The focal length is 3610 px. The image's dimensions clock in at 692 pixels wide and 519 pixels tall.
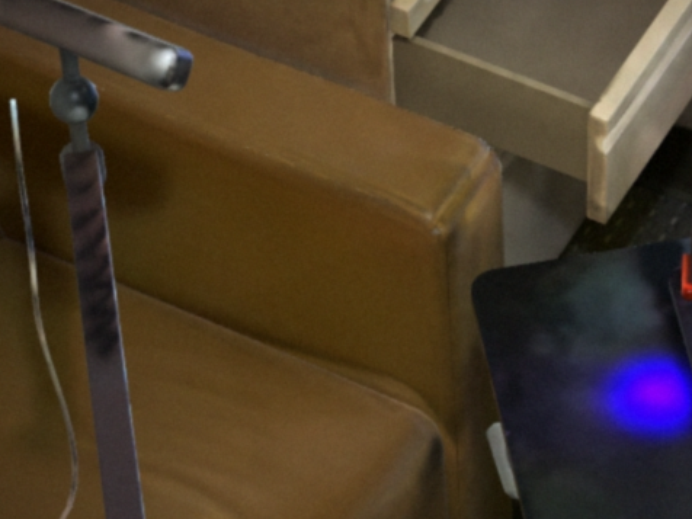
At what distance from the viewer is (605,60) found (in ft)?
10.805

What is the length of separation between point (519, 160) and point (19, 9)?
1158 millimetres

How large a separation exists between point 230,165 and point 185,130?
0.161 feet

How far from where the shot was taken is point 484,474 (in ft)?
10.848

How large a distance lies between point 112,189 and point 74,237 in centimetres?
77.3

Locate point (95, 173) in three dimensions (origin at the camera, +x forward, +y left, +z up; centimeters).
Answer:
(247.5, 17.2, 5.9)

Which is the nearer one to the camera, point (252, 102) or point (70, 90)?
point (70, 90)

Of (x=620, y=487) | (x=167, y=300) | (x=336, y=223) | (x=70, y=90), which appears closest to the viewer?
(x=70, y=90)

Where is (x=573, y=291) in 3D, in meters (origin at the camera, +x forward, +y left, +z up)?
(2.884, -0.182, -0.026)

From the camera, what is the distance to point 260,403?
125.10 inches

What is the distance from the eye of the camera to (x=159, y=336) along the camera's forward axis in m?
3.238

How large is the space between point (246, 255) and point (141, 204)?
0.108 metres

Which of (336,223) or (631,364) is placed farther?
(336,223)

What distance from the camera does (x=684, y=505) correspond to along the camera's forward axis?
2739 mm

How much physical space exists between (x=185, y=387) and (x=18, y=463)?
0.165 m

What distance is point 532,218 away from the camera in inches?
143.20

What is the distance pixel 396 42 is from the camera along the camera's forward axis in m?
3.212

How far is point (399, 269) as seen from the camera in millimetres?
3061

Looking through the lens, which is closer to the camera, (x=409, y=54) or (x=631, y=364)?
(x=631, y=364)

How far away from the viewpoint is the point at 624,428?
2.791 meters

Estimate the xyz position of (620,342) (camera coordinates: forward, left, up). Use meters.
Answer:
(2.847, -0.216, -0.065)

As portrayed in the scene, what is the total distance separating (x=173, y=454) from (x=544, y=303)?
42.5 centimetres

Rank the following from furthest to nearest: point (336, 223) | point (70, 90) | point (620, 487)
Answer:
1. point (336, 223)
2. point (620, 487)
3. point (70, 90)
